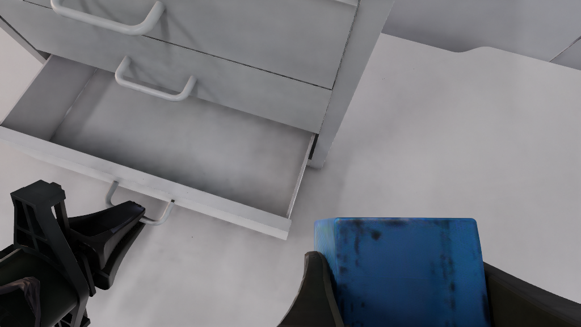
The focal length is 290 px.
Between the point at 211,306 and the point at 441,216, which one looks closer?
the point at 211,306

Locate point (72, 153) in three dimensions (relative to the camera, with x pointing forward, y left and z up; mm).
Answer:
(275, 205, 9)

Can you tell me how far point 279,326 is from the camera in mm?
67

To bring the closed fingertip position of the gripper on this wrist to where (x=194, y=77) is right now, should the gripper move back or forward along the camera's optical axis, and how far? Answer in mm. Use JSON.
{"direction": "forward", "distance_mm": 143}

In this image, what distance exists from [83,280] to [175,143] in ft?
0.586

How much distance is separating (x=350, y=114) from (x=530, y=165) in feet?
0.834

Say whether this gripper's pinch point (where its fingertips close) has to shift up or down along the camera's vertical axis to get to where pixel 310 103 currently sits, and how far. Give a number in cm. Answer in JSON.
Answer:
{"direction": "up", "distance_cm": 9.5}

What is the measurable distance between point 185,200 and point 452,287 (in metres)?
0.234

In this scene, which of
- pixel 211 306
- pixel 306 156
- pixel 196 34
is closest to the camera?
pixel 196 34

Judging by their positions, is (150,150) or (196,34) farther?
(150,150)

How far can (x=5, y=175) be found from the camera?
14.36 inches

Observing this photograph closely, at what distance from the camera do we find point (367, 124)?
41.1cm

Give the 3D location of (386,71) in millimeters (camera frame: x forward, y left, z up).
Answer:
(444, -145, 140)

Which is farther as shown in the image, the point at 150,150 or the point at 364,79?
the point at 364,79

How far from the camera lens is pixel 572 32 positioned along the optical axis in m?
0.427

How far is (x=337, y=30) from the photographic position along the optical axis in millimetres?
168

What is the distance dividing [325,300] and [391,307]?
26 millimetres

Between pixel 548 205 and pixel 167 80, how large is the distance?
0.487m

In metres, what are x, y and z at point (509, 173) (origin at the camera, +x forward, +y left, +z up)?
(0.394, -0.296, -0.013)

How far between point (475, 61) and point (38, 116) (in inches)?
23.53

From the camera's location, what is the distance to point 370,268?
0.305 ft

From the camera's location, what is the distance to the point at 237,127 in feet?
1.208

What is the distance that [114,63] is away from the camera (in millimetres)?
287

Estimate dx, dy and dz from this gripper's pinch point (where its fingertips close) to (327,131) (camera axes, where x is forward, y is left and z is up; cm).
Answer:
(16.4, 0.1, 7.5)

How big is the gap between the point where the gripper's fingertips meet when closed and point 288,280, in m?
0.238

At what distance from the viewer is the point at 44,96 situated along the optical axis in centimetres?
32.9

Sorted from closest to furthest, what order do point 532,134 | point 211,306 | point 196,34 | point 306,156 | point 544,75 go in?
point 196,34 < point 306,156 < point 211,306 < point 532,134 < point 544,75
